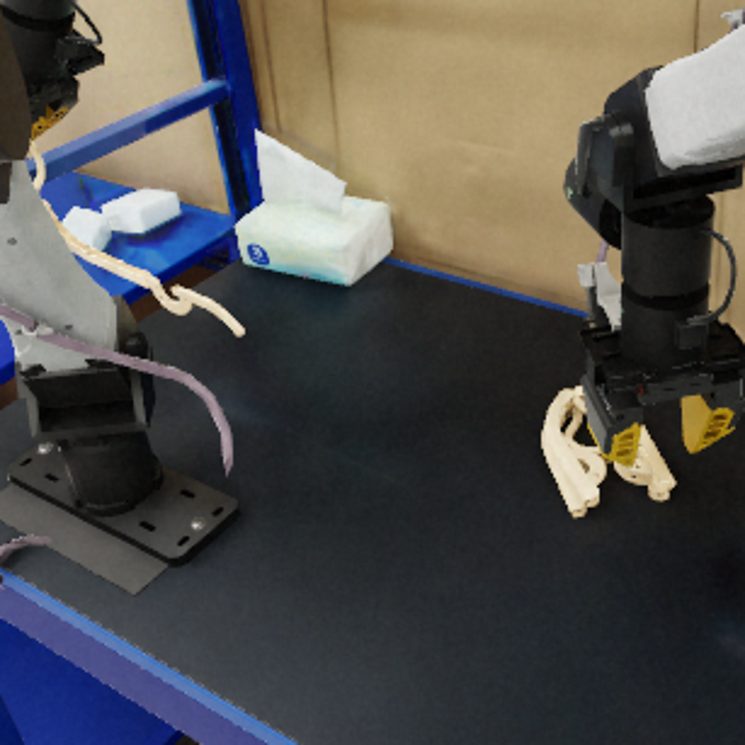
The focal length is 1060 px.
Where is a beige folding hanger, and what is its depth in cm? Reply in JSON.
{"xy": [561, 445], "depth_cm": 80.5}
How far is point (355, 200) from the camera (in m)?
1.100
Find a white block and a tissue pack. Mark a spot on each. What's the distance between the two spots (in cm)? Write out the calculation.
White block: at (163, 205), depth ~ 122.3 cm
Tissue pack: at (340, 243), depth ~ 104.0 cm
Difference across the image ~ 23.4 cm
Depth difference = 122.3 - 104.0 = 18.3 cm
Straight-line distance = sqrt(difference across the image**2 + depth difference**2) = sqrt(23.4**2 + 18.3**2) = 29.7 cm
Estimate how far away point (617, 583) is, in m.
0.710
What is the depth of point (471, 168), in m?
1.028
